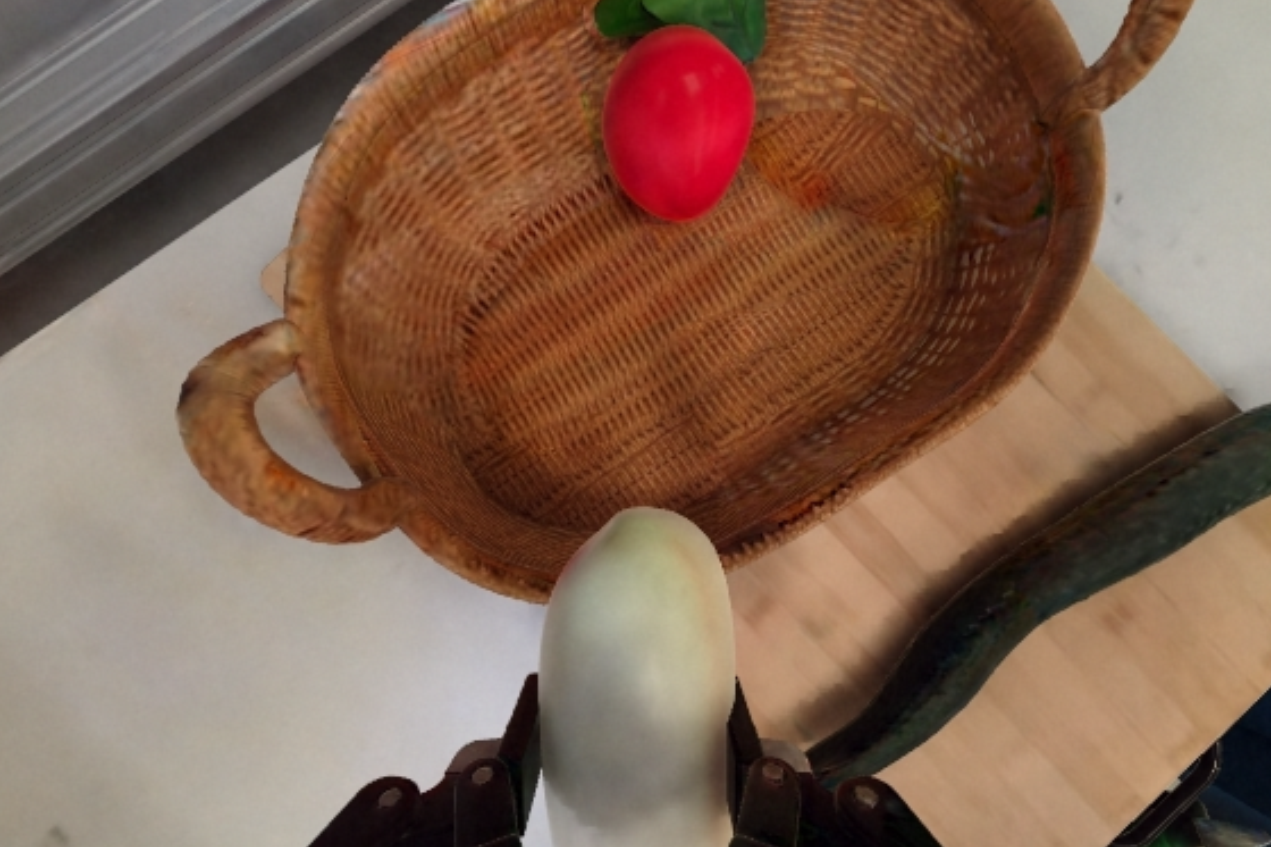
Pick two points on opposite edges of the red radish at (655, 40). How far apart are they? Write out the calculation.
Actual size ≈ 8.0 cm
Edges: (597, 28), (751, 61)
Apparent size = √((751 − 597)² + (61 − 28)²) = 157 px
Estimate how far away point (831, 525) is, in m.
0.276
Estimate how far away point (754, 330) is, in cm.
27.2
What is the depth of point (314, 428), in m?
0.302
